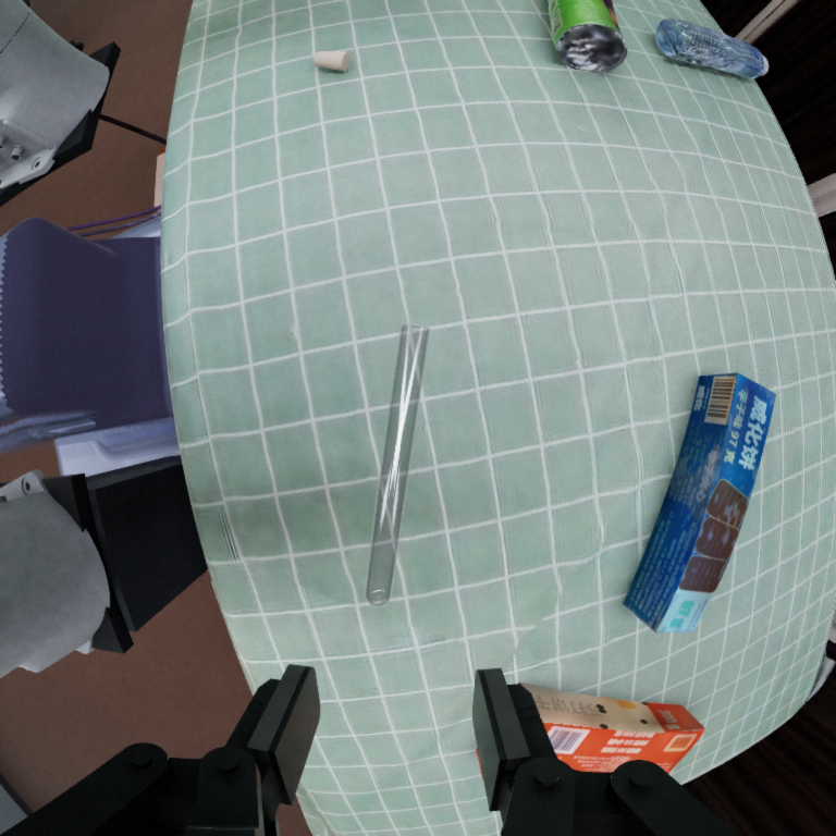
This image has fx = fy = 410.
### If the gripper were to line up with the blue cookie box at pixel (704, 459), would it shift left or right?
Right

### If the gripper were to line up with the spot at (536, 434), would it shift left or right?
Right

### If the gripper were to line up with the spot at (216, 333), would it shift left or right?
Left

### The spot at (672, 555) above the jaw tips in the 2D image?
Yes

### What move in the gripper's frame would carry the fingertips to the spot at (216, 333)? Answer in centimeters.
Left: 14.0 cm, up: 13.3 cm, forward: 17.9 cm

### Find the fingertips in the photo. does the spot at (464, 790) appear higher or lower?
Lower

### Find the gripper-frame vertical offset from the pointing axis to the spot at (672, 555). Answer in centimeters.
Down: 3.1 cm

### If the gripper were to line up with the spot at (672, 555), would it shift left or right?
Right

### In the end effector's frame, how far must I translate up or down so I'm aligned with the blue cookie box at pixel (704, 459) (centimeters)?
Up: 4.2 cm

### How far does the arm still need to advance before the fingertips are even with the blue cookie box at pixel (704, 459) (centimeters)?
About 15.8 cm

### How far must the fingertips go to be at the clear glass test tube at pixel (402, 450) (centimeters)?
About 17.4 cm

